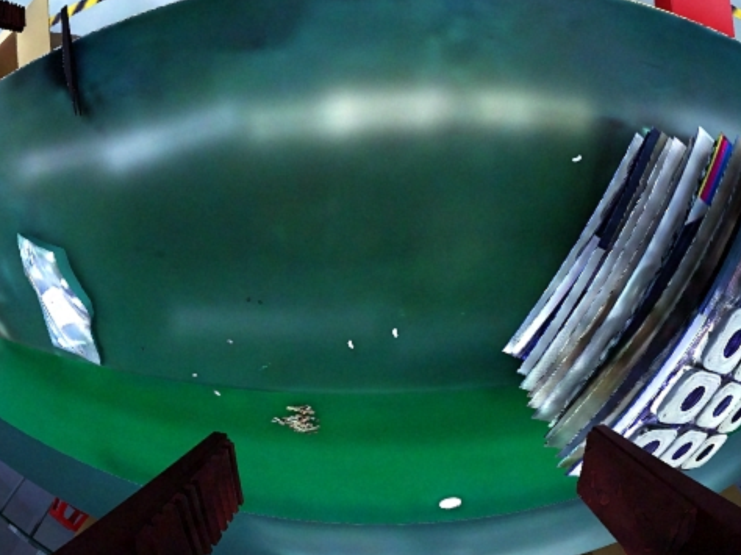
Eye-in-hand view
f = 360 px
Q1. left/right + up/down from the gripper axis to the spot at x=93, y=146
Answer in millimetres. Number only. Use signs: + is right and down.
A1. -269, -153

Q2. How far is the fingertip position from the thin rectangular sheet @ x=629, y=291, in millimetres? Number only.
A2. 192

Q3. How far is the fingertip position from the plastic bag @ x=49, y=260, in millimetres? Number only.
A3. 395

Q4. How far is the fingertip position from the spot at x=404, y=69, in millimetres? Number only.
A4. 230

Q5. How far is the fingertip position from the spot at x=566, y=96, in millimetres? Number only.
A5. 258

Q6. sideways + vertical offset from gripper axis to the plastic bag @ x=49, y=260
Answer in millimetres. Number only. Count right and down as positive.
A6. -353, -50

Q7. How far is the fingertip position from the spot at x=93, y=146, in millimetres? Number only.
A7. 343

